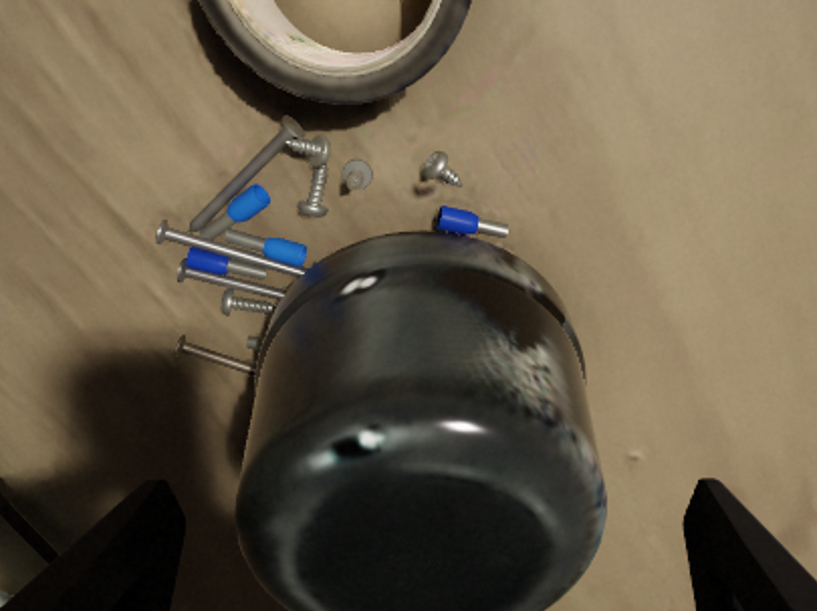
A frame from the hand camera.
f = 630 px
The gripper's remaining advance to be level with the black tape roll at (265,27) is 4cm.
To line up with the blue ferrule at (235,236), the gripper must shift left.
Laterally, the dark wire at (45,551) lies away from the gripper tips by 11cm left.
The Euclidean distance from the gripper fingertips to the screw at (265,307) is 6cm.
Seen from the wrist camera, the navy ferrule at (220,263) is offset from the fingertips by 5cm left.
From the hand's current position, the nail at (192,347) is to the left.
